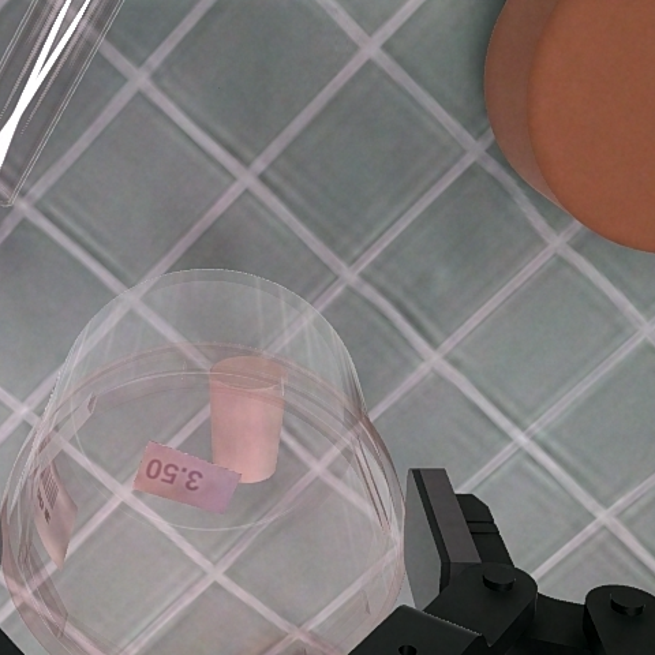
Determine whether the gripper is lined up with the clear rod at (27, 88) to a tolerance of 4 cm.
No.
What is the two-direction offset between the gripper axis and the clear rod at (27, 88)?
0.04 m to the left, then 0.07 m up.
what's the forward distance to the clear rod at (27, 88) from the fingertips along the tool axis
0.07 m.
